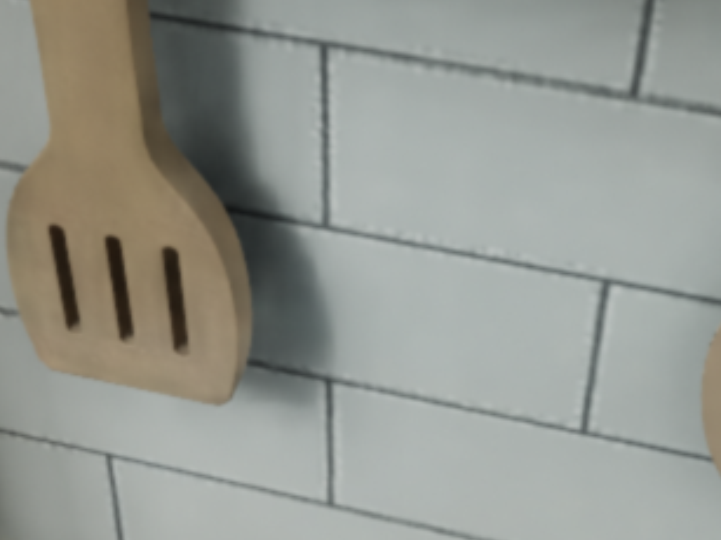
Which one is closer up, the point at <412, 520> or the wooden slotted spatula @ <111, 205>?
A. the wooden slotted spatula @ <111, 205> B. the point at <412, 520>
A. the wooden slotted spatula @ <111, 205>
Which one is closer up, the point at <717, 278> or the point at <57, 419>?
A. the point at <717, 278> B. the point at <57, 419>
A. the point at <717, 278>
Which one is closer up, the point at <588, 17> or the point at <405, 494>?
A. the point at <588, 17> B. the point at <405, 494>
A. the point at <588, 17>
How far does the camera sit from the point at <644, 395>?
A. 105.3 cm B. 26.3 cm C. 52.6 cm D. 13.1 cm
B. 26.3 cm
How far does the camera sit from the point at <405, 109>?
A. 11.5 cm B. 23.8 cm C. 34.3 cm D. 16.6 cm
B. 23.8 cm
